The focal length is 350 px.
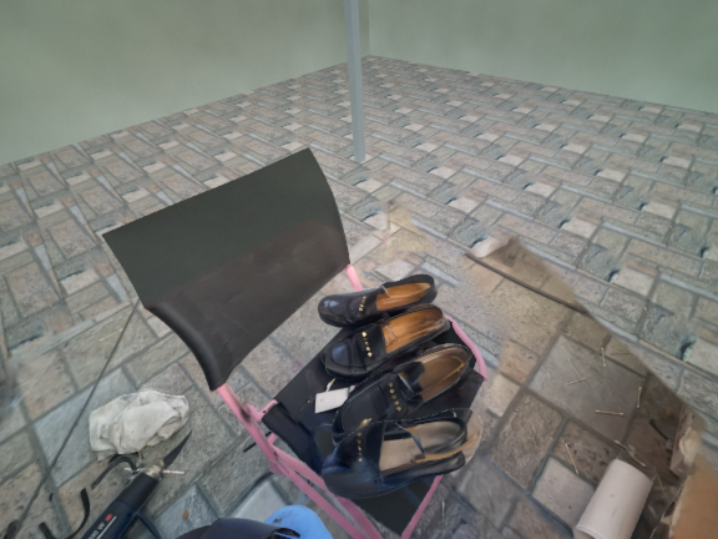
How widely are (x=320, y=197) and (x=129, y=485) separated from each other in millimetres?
847

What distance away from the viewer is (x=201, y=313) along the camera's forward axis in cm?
61.7

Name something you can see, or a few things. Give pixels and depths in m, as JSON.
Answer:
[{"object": "white roll", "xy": [628, 487], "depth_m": 0.786}, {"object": "folding chair", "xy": [238, 256], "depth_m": 0.653}, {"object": "white rag", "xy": [151, 411], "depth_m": 1.022}, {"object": "black loafer", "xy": [387, 296], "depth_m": 0.849}]

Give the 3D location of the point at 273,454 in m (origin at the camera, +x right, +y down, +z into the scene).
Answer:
(-0.183, 0.399, 0.761)

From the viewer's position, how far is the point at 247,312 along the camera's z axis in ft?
2.26

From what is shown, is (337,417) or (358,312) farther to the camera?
(358,312)

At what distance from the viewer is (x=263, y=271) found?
0.70m

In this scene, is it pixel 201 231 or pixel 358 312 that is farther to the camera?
pixel 358 312

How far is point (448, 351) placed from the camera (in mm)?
720

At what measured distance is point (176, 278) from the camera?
572 millimetres

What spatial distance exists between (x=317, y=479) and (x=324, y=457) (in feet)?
0.26

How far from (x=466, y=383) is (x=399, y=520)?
278mm

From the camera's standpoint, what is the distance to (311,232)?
2.514 ft

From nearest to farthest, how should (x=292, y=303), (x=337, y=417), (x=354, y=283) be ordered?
1. (x=337, y=417)
2. (x=292, y=303)
3. (x=354, y=283)

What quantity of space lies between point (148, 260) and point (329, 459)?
1.381 ft

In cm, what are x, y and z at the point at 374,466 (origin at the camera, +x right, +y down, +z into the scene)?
(2.5, 30.5, 54.2)

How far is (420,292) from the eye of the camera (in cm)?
84.1

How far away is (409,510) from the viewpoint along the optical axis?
21.82 inches
